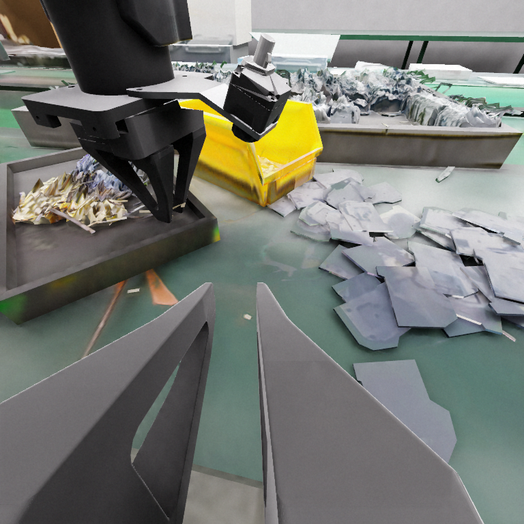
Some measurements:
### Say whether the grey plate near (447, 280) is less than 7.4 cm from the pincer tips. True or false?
False.

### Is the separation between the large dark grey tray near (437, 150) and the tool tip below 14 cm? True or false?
False.

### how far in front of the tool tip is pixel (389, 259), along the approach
9.8 cm.

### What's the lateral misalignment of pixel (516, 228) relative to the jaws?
22.9 cm right.

